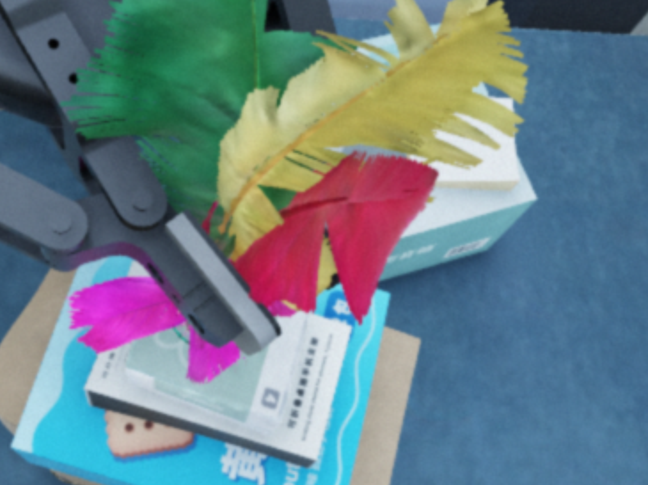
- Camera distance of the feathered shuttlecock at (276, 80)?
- Approximately 137 mm
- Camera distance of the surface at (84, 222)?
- Approximately 161 mm
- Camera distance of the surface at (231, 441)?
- Approximately 328 mm
